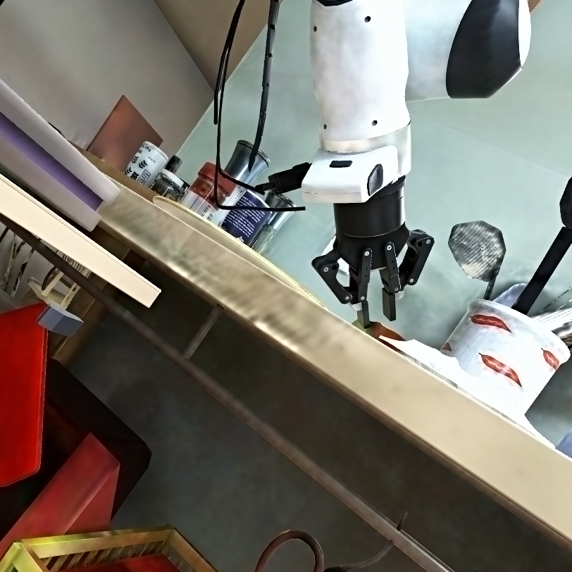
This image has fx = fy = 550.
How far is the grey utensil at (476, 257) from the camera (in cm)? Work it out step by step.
Actual span: about 6.9 cm
Endpoints: (449, 248), (500, 266)
Span in the image = sqrt((500 - 449)^2 + (266 - 248)^2) = 54 px
Depth = focal length * actual span / span in the image = 550 * 6.9 / 54 = 70.3 cm
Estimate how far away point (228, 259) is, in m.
0.47
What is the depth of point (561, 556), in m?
0.75
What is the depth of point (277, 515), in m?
0.93
